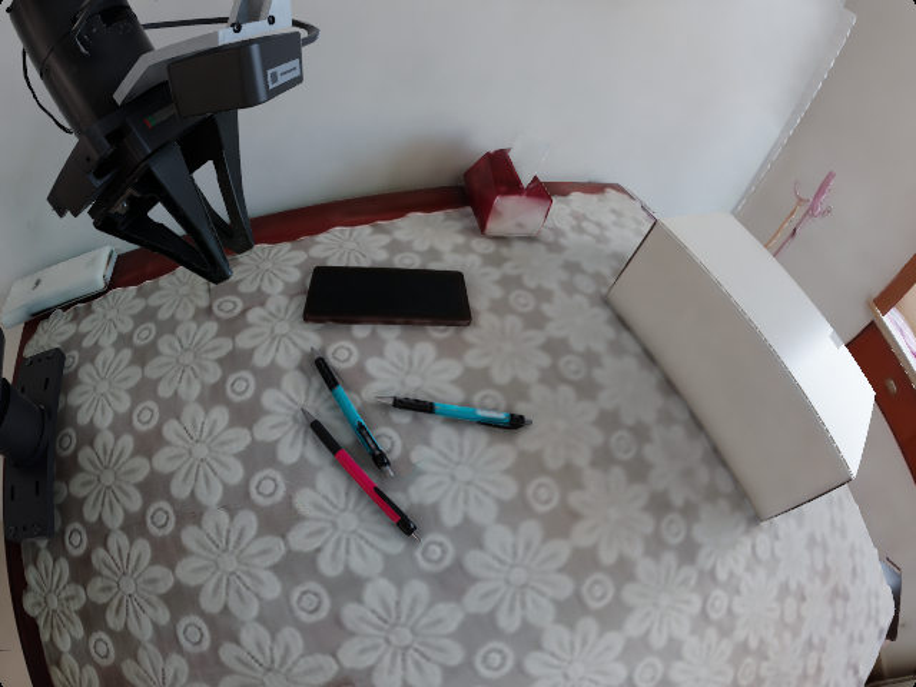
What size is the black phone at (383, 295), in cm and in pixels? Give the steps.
Physical span ≈ 16.7 cm
Opposite edges: (308, 294), (467, 297)
Span in the image = sqrt((467 - 308)^2 + (297 - 294)^2) = 159 px
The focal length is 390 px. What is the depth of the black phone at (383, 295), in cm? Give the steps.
Depth = focal length * physical span / span in the image = 390 * 16.7 / 159 = 41.0 cm
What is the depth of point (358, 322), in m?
0.37
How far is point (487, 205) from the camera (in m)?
0.48
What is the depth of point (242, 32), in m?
0.09
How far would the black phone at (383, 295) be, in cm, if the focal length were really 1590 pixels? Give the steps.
Depth = focal length * physical span / span in the image = 1590 * 16.7 / 159 = 167.0 cm
